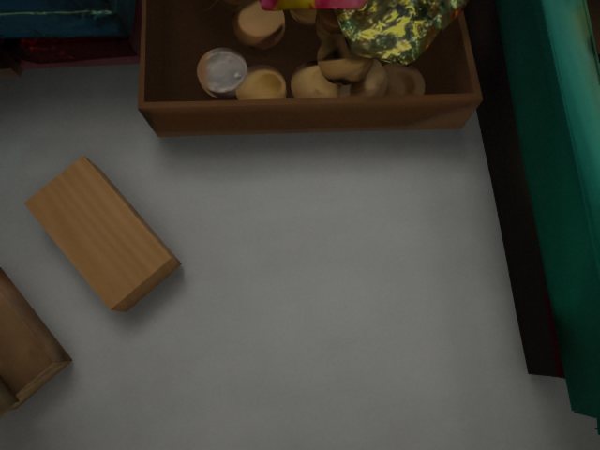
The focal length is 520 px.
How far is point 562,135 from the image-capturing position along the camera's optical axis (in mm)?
199

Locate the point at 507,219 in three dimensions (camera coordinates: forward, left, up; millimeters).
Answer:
(362, -145, 4)

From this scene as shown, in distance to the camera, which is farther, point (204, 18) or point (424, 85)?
point (204, 18)

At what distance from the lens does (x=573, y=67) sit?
0.649ft

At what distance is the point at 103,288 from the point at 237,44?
0.210 meters

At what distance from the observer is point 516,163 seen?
0.341 m

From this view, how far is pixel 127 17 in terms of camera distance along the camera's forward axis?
0.357 metres

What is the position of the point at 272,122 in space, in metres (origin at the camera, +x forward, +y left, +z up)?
(0.373, 0.020, 0.074)

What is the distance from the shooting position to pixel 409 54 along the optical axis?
1.175ft

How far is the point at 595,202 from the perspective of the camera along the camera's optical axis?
0.188 metres

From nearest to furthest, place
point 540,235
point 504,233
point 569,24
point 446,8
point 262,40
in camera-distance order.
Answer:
1. point 569,24
2. point 540,235
3. point 446,8
4. point 504,233
5. point 262,40

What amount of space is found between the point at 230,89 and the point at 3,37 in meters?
0.162

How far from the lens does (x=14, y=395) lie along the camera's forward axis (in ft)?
1.076

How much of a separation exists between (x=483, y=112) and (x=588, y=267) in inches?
8.49

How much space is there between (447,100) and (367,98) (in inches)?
2.08

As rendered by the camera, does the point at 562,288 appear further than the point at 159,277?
No

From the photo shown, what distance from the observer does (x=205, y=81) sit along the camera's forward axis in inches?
15.28

